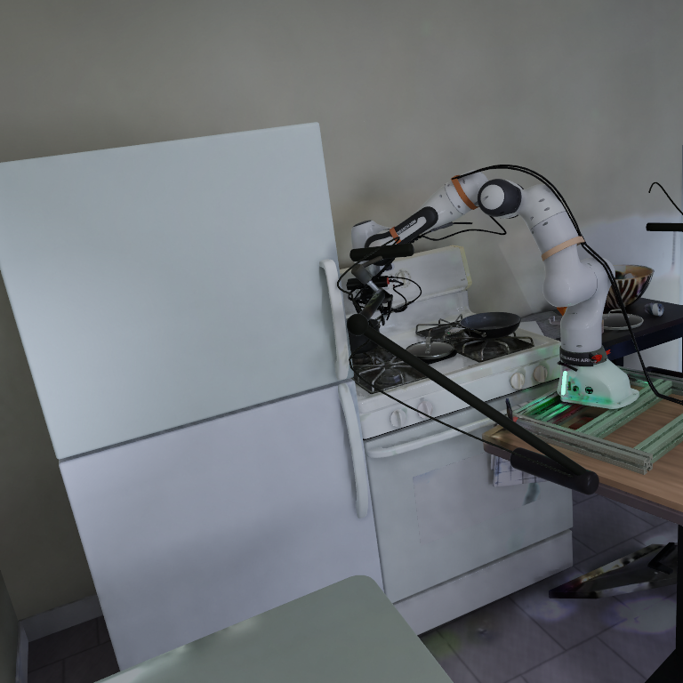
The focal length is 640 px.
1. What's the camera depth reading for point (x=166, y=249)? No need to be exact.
Approx. 5ft.
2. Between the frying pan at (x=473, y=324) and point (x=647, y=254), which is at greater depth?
Point (x=647, y=254).
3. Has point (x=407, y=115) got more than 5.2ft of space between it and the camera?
Yes.
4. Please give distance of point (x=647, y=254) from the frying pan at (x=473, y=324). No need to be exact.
Approx. 5ft.
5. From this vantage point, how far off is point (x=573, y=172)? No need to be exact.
Approx. 10ft.
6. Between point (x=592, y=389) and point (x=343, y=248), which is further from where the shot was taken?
Point (x=343, y=248).
